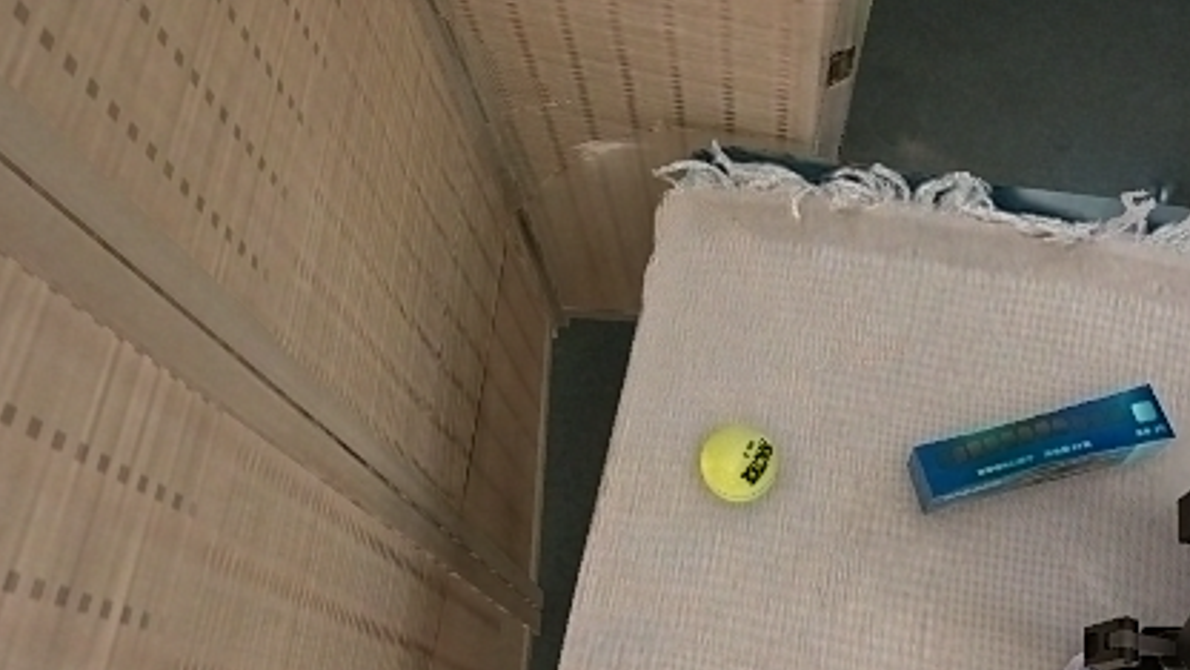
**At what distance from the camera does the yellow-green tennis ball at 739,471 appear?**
84.4 cm

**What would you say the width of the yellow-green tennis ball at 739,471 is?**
6.4 cm

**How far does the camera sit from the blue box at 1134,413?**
84.8 cm

